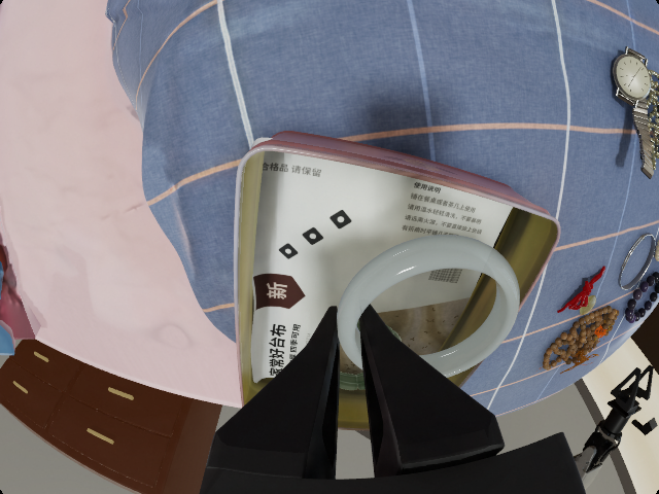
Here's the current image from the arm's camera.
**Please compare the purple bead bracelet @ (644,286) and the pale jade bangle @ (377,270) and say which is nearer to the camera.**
The pale jade bangle

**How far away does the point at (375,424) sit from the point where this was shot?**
82 mm

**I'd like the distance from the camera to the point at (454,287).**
176 mm

